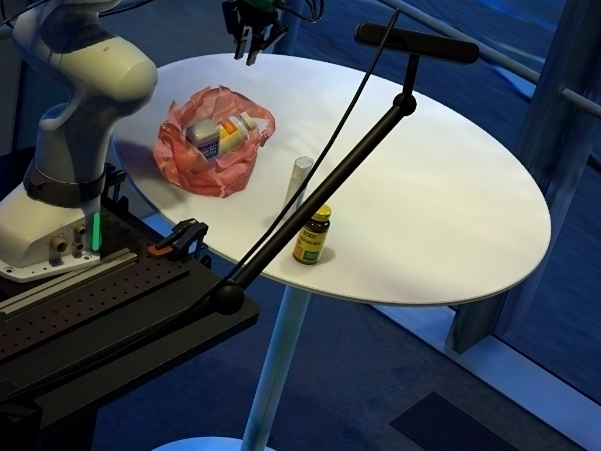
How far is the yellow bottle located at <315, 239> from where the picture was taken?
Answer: Its depth is about 2.3 m.
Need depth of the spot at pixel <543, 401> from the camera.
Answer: About 3.9 m.
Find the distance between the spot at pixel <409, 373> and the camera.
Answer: Estimated at 3.9 m.
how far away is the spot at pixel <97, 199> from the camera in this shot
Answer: 2.1 m from the camera.
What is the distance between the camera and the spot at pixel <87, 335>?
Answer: Depth: 2.1 m.
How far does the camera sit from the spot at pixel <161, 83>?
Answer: Roughly 2.8 m.
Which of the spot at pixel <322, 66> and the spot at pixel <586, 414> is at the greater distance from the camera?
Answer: The spot at pixel <586, 414> is more distant.
